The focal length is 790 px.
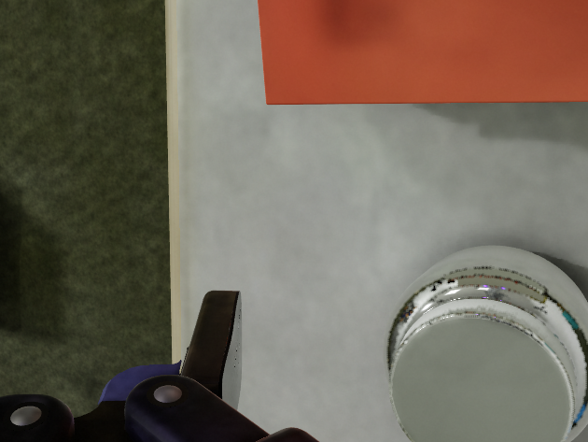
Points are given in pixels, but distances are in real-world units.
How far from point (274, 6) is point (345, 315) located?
0.530 ft

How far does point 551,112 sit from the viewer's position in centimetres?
29.2

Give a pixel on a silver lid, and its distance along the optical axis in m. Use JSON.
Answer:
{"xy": [483, 394], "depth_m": 0.267}

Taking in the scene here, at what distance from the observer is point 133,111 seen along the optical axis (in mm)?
874

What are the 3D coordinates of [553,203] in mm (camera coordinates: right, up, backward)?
(100, 7, -301)

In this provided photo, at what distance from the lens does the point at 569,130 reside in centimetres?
29.1

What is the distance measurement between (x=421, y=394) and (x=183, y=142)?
154mm

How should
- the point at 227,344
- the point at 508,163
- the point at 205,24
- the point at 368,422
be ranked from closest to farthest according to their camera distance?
the point at 227,344 → the point at 508,163 → the point at 205,24 → the point at 368,422

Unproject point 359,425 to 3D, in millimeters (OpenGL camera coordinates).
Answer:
(30, -93, -360)

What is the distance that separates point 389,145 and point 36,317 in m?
0.799

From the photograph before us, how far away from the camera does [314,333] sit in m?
0.355

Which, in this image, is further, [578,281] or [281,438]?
[578,281]

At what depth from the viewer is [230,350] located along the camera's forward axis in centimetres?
13.3

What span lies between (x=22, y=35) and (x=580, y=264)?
763 mm

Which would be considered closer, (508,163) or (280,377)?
(508,163)

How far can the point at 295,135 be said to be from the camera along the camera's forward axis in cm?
33.1

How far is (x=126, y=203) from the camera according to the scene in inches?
35.92

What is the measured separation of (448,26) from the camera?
0.208 meters
